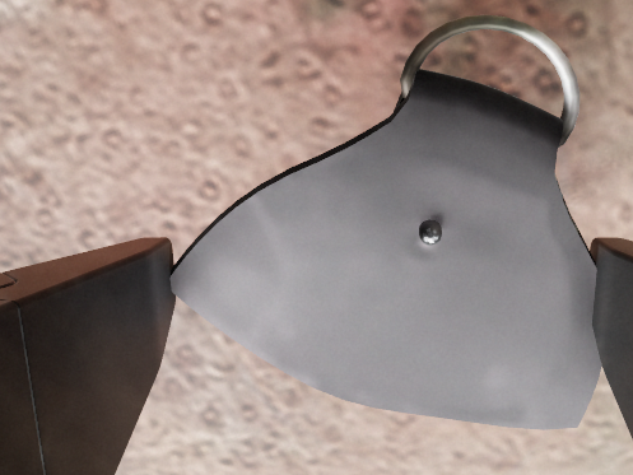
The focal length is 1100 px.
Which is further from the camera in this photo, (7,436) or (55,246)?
(55,246)

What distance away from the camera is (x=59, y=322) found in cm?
11.9

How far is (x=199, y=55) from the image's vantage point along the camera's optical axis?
18.5 centimetres

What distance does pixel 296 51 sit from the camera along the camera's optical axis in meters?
0.18

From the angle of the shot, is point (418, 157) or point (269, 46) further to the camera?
point (269, 46)

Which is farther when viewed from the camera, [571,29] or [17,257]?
[17,257]

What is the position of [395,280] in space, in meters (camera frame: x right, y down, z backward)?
(0.011, 0.006, -0.159)

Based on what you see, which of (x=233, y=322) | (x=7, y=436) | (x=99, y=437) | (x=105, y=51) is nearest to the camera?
(x=7, y=436)

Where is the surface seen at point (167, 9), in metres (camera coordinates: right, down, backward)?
(-0.025, -0.038, -0.182)

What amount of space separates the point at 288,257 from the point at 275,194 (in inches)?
0.47

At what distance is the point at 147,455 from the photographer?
224 mm

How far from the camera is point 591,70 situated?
182 mm

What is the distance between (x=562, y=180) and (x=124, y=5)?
8.1 cm

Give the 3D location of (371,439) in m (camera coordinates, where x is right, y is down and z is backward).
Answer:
(0.011, 0.040, -0.219)

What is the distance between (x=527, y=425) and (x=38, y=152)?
0.314 feet

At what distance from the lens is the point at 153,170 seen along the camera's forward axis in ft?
0.64

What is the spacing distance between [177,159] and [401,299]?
55mm

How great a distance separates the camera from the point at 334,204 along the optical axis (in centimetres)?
15.2

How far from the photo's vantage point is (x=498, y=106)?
14.4 cm

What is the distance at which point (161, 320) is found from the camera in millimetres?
154

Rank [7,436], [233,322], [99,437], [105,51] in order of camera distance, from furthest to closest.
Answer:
[105,51] → [233,322] → [99,437] → [7,436]

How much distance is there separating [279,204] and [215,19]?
4.5cm

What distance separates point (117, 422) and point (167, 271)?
2.7cm
